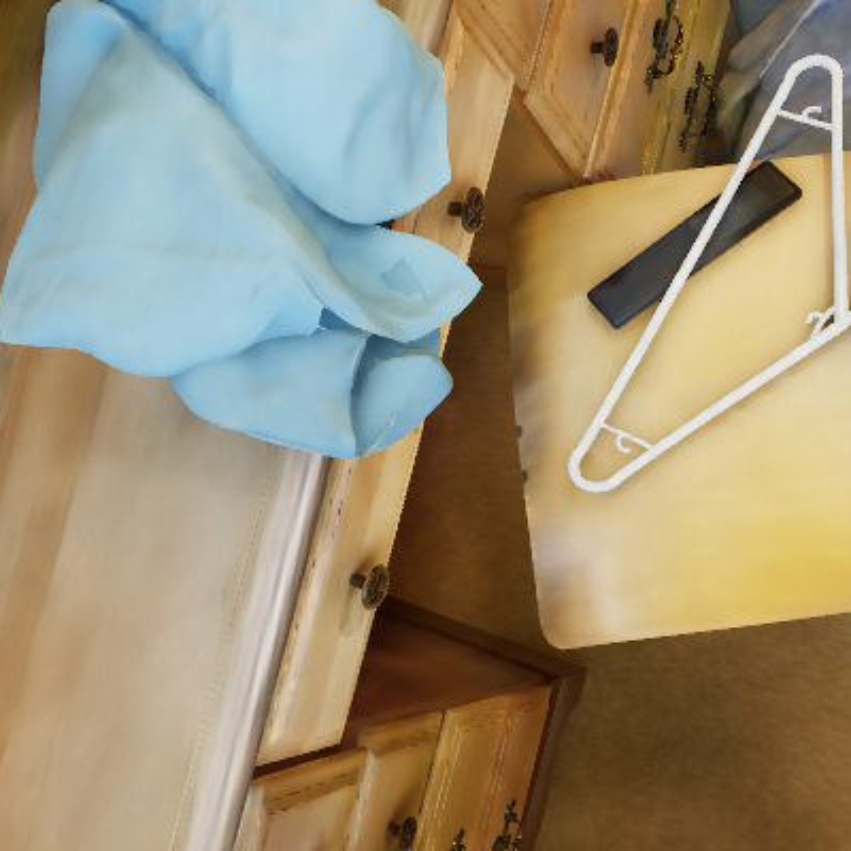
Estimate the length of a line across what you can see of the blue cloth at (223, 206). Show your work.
True size ≈ 24.6 cm
Edge pixels: (34, 175), (435, 242)
Size in pixels = √((435 - 34)² + (242 - 175)²) = 407 px
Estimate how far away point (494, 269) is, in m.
1.200
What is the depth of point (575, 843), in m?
1.134
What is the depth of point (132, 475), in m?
0.582
